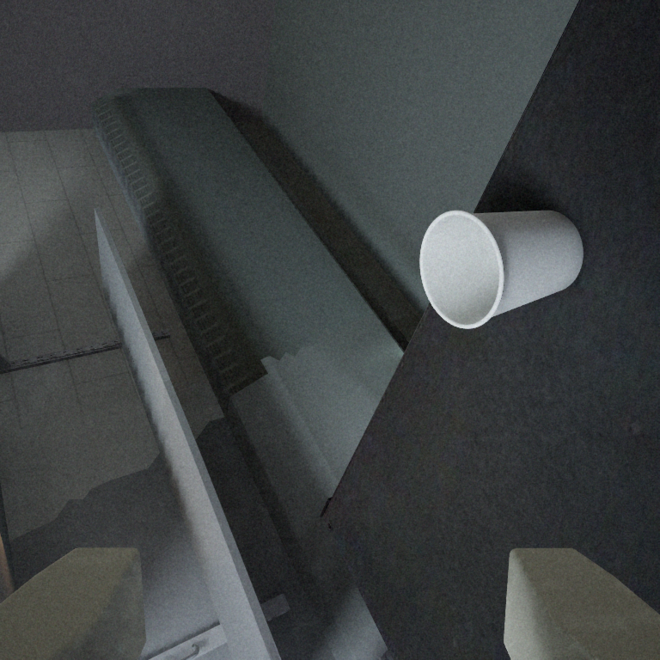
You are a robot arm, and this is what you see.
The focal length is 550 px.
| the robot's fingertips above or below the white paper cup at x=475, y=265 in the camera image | Below |
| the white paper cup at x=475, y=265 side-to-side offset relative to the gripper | Right by 4.6 inches |
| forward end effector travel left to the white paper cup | 13.2 inches |
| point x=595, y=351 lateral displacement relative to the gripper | Right by 7.8 inches |
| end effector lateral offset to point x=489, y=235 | Right by 4.0 inches |
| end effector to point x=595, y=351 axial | 11.6 inches |
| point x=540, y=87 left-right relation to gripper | Right |
